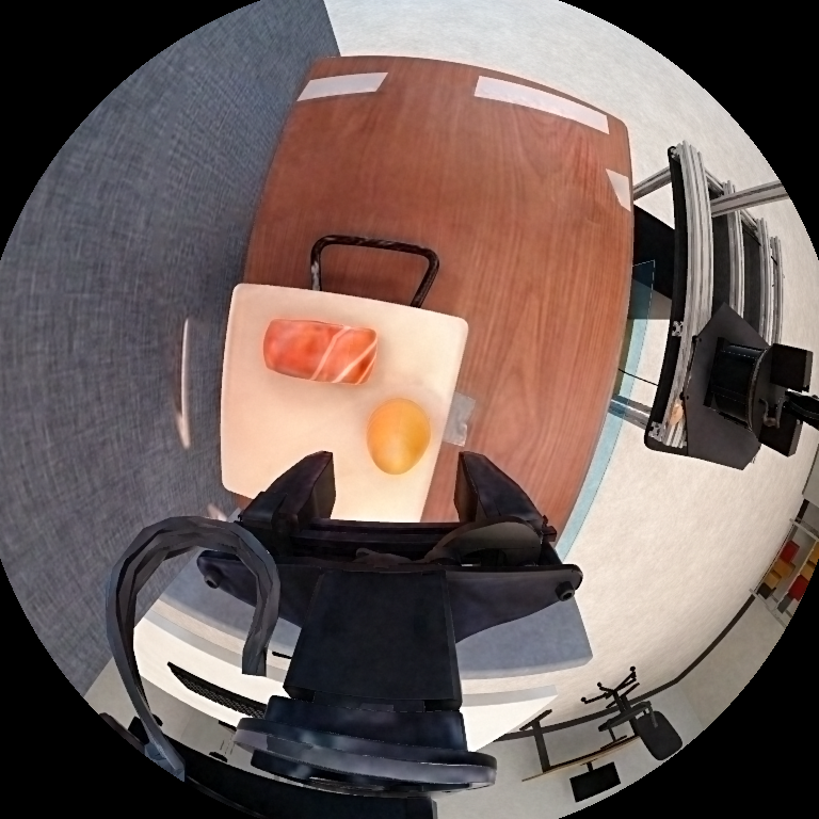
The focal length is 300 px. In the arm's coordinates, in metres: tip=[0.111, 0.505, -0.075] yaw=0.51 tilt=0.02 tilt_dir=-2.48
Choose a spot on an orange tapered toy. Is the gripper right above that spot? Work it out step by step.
Orange tapered toy: pixel (400, 424)
Spot straight below the gripper: (395, 472)
Gap right in the picture ≈ 0.002 m
Gap up in the picture ≈ 0.017 m
Picture right, in the arm's axes = (cos(yaw), sin(yaw)) = (cos(0.51), sin(0.51)) = (0.873, 0.488)
Picture up, in the arm's axes = (-sin(yaw), cos(yaw)) = (-0.488, 0.873)
Move = gap right × picture right + gap up × picture up = 0.002 × (0.873, 0.488) + 0.017 × (-0.488, 0.873) = (-0.007, 0.016) m
Target = tip + move = (0.111, 0.505) + (-0.007, 0.016) = (0.104, 0.521) m
Length of the move = √((-0.007)² + 0.016²) = 0.017 m
Lined up (within 0.02 m)? 0.017 < 0.02, so yes
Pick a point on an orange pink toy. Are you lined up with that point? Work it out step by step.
Orange pink toy: pixel (327, 355)
Spot straight below the gripper: (395, 472)
Gap right in the picture ≈ -0.033 m
Gap up in the picture ≈ 0.048 m
Picture right, in the arm's axes = (cos(yaw), sin(yaw)) = (cos(0.51), sin(0.51)) = (0.873, 0.488)
Picture up, in the arm's axes = (-sin(yaw), cos(yaw)) = (-0.488, 0.873)
Move = gap right × picture right + gap up × picture up = -0.033 × (0.873, 0.488) + 0.048 × (-0.488, 0.873) = (-0.052, 0.026) m
Target = tip + move = (0.111, 0.505) + (-0.052, 0.026) = (0.059, 0.531) m
Length of the move = √((-0.052)² + 0.026²) = 0.058 m
Lined up (within 0.02 m)? 0.058 ≥ 0.02, so no
